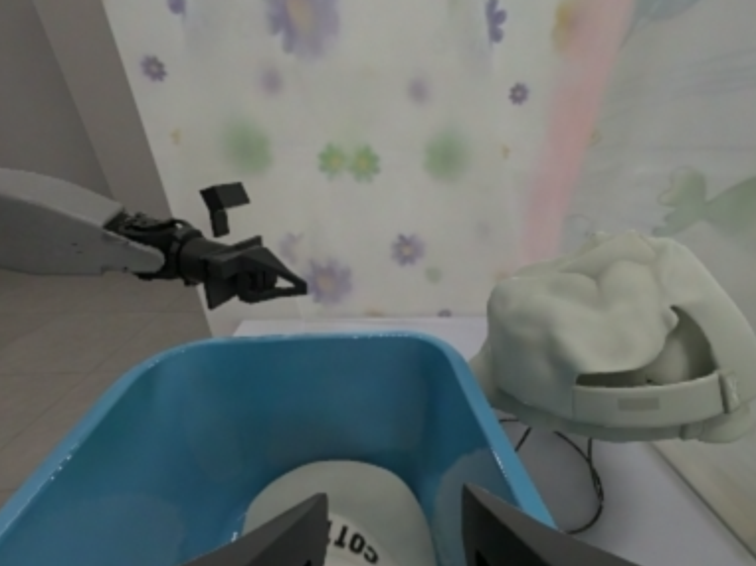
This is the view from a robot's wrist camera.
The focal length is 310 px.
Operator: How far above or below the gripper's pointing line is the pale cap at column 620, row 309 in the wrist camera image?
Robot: 5.0 centimeters up
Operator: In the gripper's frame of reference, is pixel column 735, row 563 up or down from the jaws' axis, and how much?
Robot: 18.3 centimeters down
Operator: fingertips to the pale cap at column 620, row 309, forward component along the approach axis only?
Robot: Roughly 9.2 centimeters
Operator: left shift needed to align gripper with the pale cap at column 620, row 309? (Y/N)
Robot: N
